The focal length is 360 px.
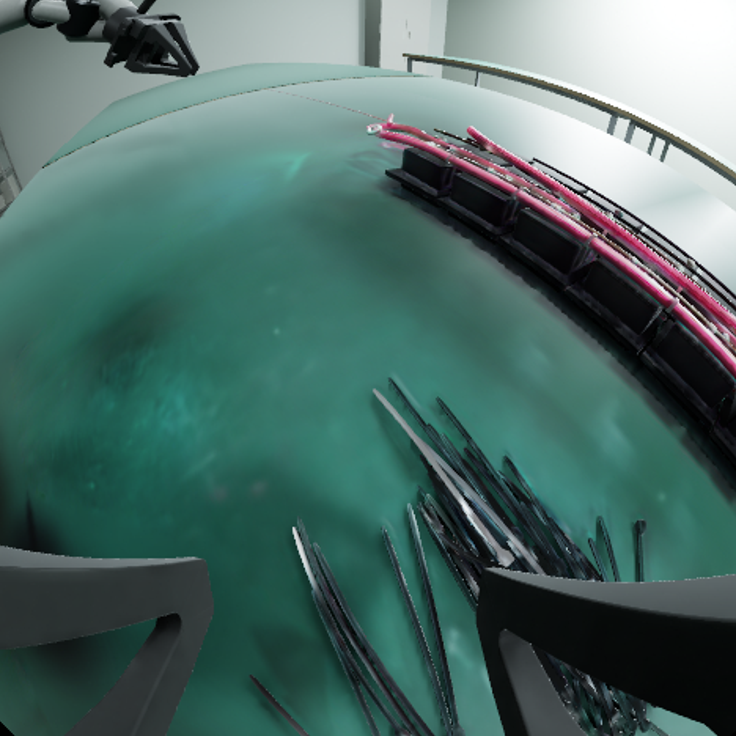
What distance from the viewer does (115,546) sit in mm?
93

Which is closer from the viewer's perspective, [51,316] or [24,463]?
[24,463]

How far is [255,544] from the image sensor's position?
0.099 metres

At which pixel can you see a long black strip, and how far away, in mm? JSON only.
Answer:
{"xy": [526, 220], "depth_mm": 169}

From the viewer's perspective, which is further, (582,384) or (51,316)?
(51,316)

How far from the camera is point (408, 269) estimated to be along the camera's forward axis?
0.599 feet

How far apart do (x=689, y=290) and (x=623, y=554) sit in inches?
4.89

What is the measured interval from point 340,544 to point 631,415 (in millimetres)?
131

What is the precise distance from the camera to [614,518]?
0.100 meters

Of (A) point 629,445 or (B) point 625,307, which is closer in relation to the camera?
(A) point 629,445

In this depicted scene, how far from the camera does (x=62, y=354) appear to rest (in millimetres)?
146

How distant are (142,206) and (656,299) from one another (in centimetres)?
37.3

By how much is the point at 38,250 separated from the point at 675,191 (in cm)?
81.4

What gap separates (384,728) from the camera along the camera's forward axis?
0.064m

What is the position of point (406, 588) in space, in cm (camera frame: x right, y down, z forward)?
(1.1, 6.4, 9.0)

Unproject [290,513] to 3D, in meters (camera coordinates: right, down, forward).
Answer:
(-0.025, 0.046, 0.106)

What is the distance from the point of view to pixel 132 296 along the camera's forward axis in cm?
17.3

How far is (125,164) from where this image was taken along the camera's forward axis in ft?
1.168
